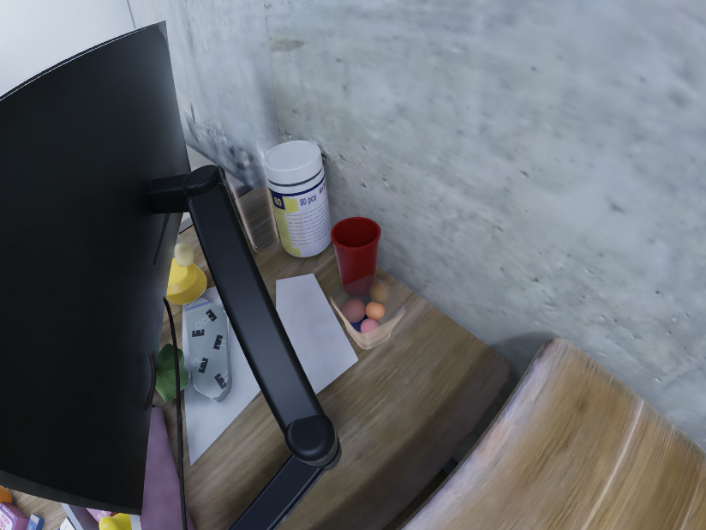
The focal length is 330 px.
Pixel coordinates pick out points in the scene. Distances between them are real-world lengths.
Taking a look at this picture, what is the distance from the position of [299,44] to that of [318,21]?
0.065m

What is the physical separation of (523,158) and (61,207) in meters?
0.419

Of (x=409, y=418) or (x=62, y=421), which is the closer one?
(x=62, y=421)

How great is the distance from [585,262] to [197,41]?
37.47 inches

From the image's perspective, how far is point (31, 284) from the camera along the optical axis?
13.8 cm

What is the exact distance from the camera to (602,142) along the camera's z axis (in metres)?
0.221

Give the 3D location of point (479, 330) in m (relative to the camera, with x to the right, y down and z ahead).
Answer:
(0.213, 0.110, 0.514)

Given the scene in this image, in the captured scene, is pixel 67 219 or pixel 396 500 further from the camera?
pixel 396 500

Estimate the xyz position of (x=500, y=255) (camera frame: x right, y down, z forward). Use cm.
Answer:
(19.3, -1.2, 39.7)

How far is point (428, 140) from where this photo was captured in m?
0.380

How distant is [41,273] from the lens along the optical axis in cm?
14.8

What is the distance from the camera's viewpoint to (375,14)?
30.8cm

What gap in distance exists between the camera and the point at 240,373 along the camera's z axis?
1.613 ft

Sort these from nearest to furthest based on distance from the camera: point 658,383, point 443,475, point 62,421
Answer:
point 62,421 < point 658,383 < point 443,475

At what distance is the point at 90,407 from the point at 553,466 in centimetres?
45.6

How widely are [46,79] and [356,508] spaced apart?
1.876 feet

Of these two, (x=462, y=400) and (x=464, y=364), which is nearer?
(x=462, y=400)

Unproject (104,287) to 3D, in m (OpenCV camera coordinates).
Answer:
(-0.215, 0.021, 0.226)

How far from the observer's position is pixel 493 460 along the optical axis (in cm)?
27.9

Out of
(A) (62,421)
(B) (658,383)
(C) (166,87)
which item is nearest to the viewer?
(A) (62,421)

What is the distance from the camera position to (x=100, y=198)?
21.7 cm

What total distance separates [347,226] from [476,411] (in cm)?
36.1

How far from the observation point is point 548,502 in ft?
0.776
